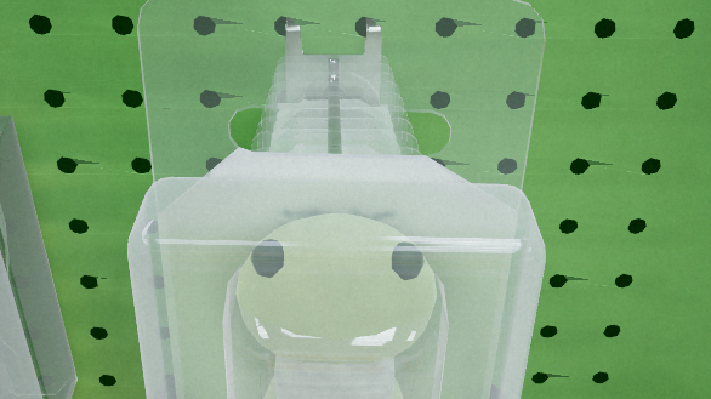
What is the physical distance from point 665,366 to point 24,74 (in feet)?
0.870

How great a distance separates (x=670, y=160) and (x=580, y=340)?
0.274 ft

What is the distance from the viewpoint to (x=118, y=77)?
0.272 m

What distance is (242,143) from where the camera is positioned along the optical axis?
28.6cm

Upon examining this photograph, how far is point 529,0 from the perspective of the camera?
0.261 m

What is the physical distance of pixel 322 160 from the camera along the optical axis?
79mm

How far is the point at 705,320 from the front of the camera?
33.2 cm

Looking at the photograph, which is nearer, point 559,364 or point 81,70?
point 81,70

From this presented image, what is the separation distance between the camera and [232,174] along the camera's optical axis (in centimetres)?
8.0

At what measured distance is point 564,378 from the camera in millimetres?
347

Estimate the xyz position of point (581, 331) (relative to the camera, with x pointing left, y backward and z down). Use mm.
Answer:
(-89, -333, 52)

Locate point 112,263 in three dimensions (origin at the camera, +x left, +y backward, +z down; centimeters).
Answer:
(8.9, -31.1, 2.3)

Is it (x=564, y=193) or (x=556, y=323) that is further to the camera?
(x=556, y=323)

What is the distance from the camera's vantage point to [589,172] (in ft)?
0.967

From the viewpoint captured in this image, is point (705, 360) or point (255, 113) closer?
point (255, 113)

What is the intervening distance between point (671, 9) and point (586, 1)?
0.027 m

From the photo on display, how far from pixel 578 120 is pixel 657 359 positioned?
11.8cm
